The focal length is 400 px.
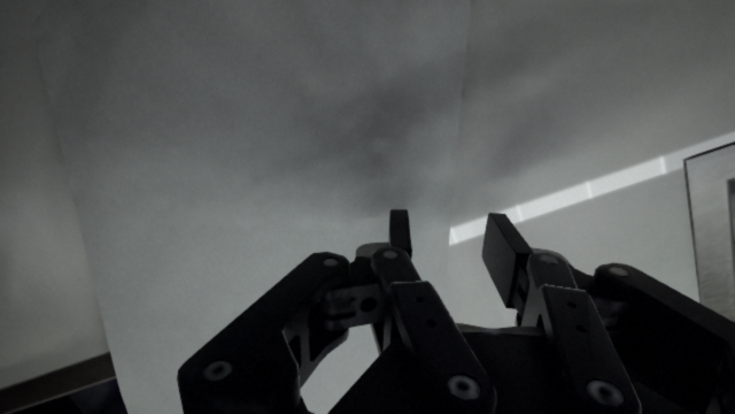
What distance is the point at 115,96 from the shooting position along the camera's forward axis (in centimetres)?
17.6

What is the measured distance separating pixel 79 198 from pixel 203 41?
0.324 ft

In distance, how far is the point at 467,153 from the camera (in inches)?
7.17

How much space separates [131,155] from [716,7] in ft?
0.827

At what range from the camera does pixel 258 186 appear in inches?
7.44

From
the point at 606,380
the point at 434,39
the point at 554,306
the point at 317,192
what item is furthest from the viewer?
the point at 317,192

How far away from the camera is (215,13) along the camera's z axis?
0.535 feet

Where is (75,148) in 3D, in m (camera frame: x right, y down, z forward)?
(-0.134, -0.026, 0.185)

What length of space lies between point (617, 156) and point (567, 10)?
6.7cm

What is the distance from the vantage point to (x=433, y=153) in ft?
0.594

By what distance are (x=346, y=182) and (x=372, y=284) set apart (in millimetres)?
75

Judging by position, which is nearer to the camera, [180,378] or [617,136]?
[180,378]

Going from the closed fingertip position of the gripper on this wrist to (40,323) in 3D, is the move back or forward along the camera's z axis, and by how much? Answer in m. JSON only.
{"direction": "forward", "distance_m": 0.050}

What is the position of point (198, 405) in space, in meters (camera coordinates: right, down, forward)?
(-0.032, 0.038, 0.077)

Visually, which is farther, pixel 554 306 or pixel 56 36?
pixel 56 36

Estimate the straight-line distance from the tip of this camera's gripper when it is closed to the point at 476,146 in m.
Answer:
0.042

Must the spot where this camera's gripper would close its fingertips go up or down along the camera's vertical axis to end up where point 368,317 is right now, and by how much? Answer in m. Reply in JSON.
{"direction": "down", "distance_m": 0.023}

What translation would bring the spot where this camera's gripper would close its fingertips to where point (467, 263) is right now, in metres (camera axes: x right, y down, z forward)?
(0.018, 0.017, 0.029)

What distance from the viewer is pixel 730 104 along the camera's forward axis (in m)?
0.171

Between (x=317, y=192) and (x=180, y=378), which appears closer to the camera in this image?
(x=180, y=378)

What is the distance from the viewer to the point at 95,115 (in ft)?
0.589

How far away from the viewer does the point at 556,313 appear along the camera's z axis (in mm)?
94

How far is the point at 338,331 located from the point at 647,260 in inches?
6.45

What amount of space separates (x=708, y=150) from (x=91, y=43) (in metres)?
0.269

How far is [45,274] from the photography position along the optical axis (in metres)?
0.212

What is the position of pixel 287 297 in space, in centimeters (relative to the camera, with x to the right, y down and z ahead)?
(-2.1, 2.3, 10.4)

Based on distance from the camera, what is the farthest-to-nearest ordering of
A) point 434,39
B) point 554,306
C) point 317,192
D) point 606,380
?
point 317,192 → point 434,39 → point 554,306 → point 606,380
